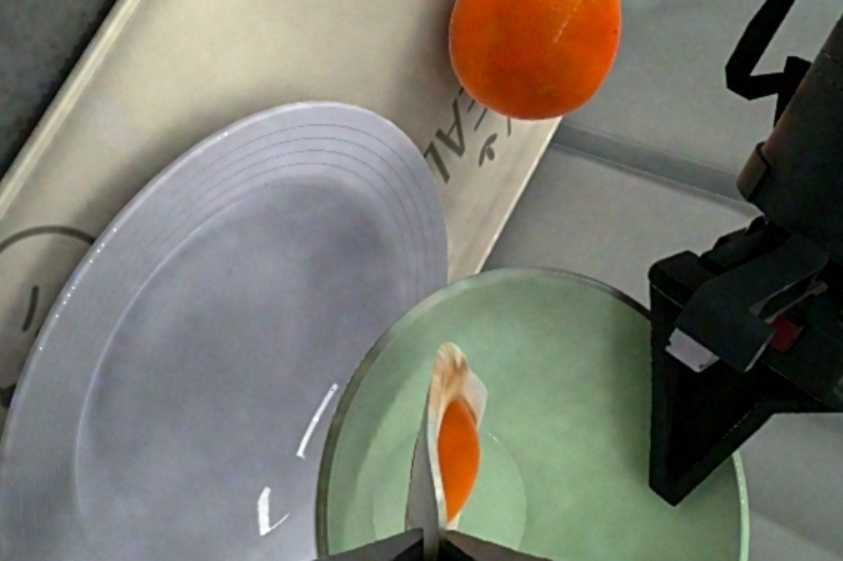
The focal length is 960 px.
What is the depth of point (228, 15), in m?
0.324
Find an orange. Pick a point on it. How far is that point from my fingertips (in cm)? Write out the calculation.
Where the fingertips would meet: pixel (432, 541), depth ≈ 18.6 cm
Orange: pixel (545, 21), depth ≈ 38.8 cm
Ahead = object depth − fingertip depth = 38.8 − 18.6 = 20.2 cm
Right of the fingertips ≈ 4.6 cm
Down from the fingertips ≈ -15.8 cm
Total distance = √(ahead² + right² + down²) = √(20.2² + 4.6² + (-15.8)²) = 26.1 cm
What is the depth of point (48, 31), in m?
0.275
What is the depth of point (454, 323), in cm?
28.2
